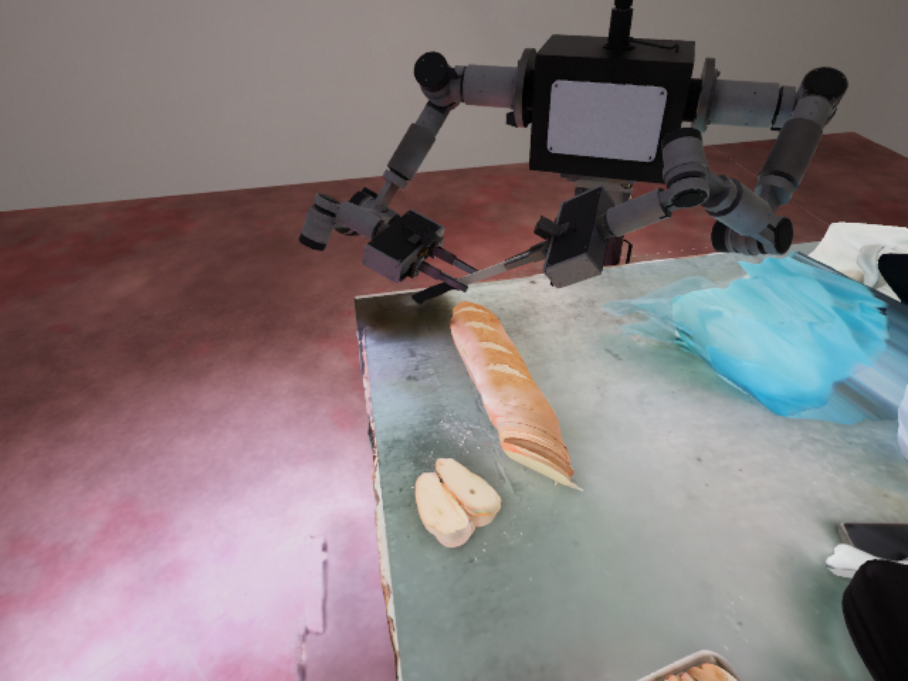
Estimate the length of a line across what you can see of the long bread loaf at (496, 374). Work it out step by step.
True span ≈ 10.5 cm
Edges: (476, 387), (522, 359)
Span in pixels = √((522 − 476)² + (387 − 359)²) = 54 px
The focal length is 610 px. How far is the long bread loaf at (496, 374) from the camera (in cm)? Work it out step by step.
Depth = focal length × true span / span in pixels = 610 × 10.5 / 54 = 118.6 cm
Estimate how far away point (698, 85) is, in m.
1.159
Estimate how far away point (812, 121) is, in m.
1.040
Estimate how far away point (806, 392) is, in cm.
109.1
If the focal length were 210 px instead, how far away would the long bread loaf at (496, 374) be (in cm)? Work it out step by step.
Depth = focal length × true span / span in pixels = 210 × 10.5 / 54 = 40.8 cm
